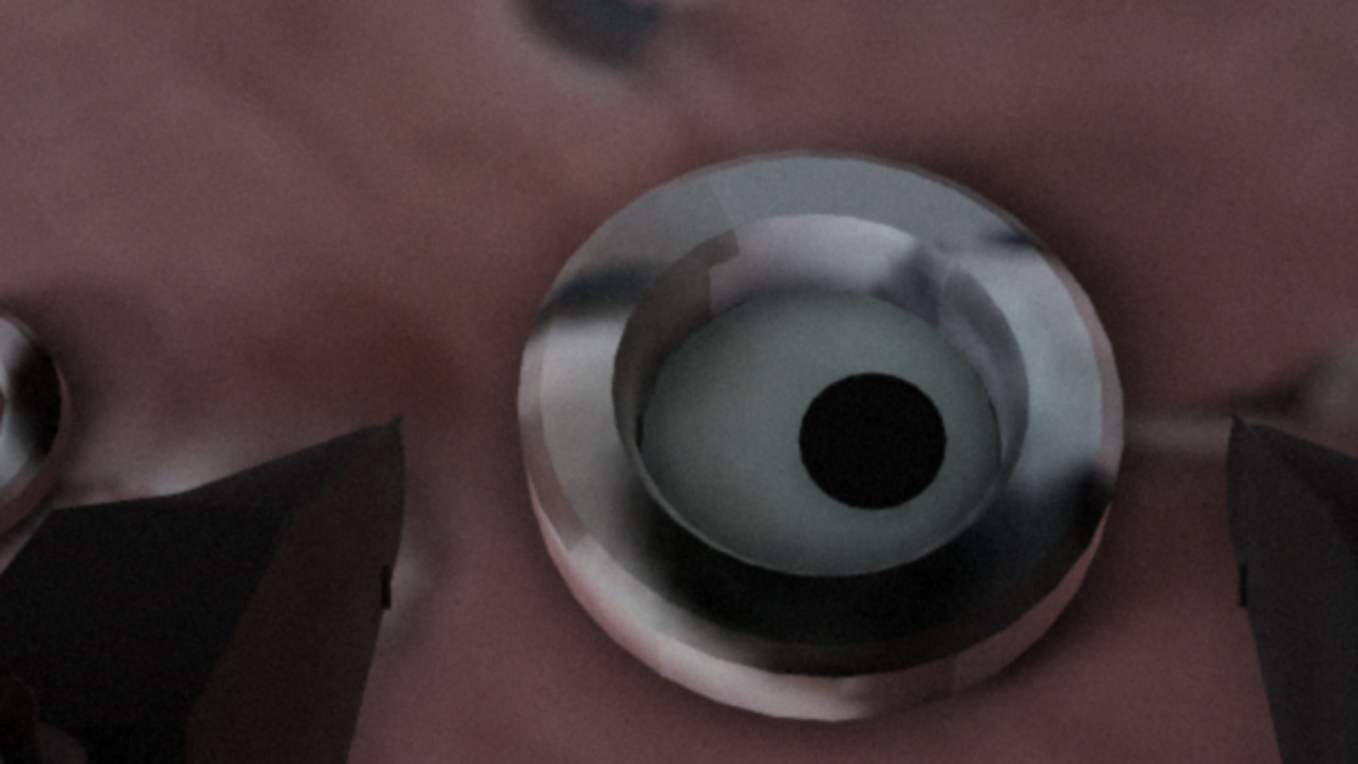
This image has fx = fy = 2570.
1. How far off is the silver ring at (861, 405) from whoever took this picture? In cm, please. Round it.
17 centimeters.
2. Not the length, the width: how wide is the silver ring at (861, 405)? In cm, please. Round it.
4 centimeters.
